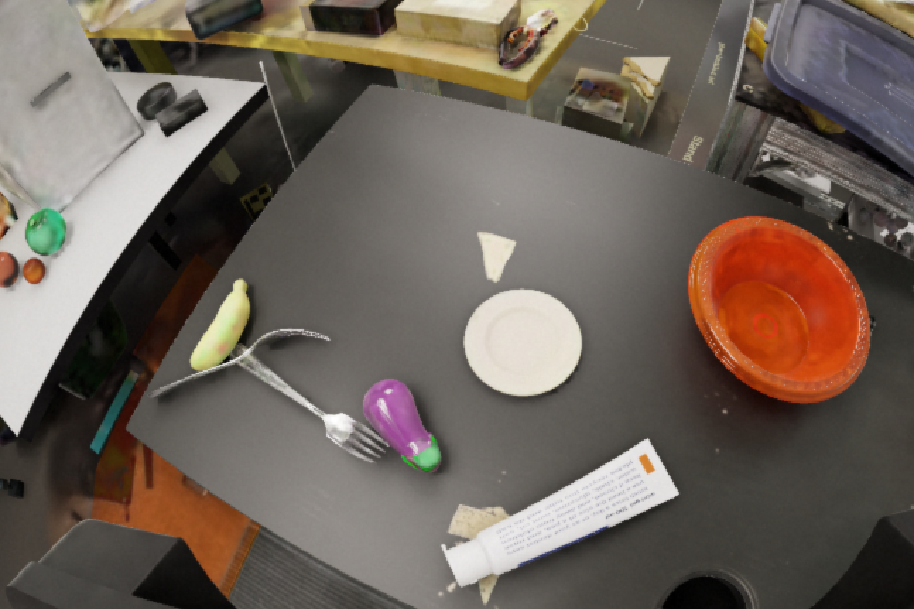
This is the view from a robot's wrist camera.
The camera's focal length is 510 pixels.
Given the red bowl at (x=808, y=312) and the small box at (x=492, y=21), the farther one from the lens is the small box.
The real-world width of the cream flat disc at (x=526, y=351) is close to 3.8 inches.
Going straight from the small box at (x=492, y=21) to the silver fork at (x=334, y=423) covers 19.1 inches.
